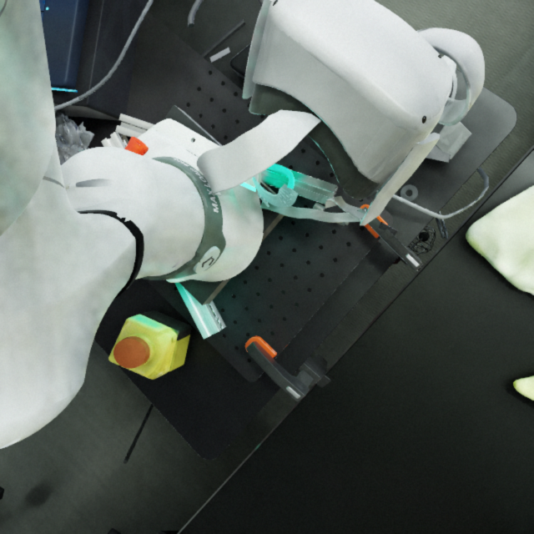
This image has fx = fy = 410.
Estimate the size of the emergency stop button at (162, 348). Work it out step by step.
Real size ≈ 10.1 cm
Edges: (121, 331), (185, 358)
Apparent size = √((185 − 121)² + (358 − 331)²) = 69 px
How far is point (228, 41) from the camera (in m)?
0.58
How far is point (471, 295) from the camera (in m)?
0.56
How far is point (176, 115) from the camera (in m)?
0.54
